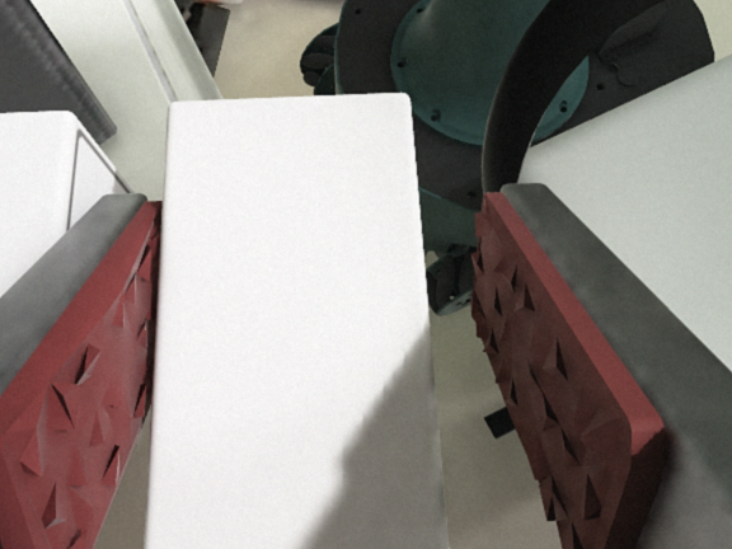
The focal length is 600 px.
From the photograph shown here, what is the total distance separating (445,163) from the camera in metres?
0.740

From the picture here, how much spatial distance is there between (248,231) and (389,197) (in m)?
0.015

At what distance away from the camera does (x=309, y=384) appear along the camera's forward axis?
5.8cm

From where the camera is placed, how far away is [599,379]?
40 mm

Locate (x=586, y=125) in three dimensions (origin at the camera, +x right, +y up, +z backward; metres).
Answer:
(0.206, 0.140, -0.573)

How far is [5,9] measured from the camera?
0.428 feet

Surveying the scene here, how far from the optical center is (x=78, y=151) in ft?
0.222

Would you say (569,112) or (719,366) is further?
(569,112)

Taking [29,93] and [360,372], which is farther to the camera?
[29,93]

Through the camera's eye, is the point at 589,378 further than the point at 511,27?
No

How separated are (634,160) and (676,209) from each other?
56 millimetres

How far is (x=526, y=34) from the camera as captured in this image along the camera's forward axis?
0.422 m

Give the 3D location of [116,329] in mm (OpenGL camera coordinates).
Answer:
(-22, -5, -52)

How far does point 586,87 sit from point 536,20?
15.87 inches

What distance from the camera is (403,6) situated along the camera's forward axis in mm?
807

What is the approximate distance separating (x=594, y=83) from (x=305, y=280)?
0.814 m

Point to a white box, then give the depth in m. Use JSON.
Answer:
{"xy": [267, 223], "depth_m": 0.063}

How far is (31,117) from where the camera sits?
2.60 inches
